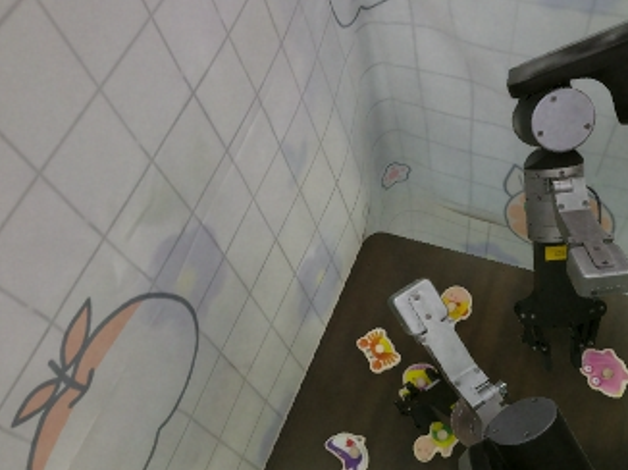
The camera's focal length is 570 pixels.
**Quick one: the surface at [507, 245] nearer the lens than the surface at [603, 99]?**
No

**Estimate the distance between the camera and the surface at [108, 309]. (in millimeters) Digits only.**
412

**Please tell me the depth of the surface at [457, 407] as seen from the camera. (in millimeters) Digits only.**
539

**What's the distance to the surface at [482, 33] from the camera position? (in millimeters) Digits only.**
725

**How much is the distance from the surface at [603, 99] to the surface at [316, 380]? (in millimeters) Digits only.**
511

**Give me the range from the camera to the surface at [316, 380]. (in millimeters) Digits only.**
744

